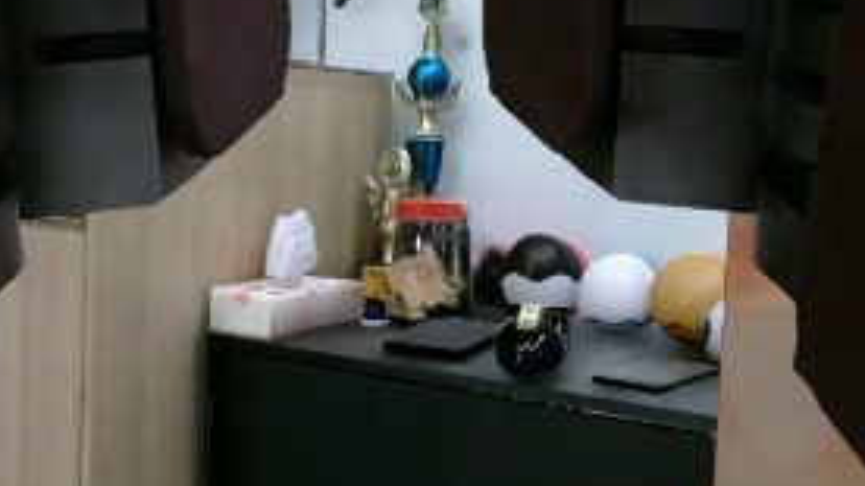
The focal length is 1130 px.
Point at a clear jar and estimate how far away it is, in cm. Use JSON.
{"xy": [418, 261], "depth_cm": 144.5}
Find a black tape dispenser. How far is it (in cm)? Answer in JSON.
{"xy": [550, 346], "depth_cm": 117.2}
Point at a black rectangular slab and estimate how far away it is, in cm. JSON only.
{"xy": [465, 346], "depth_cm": 125.3}
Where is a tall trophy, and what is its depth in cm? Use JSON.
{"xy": [424, 70], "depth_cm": 163.1}
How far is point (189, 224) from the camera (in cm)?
135.1
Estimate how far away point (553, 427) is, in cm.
111.8
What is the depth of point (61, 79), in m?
0.10
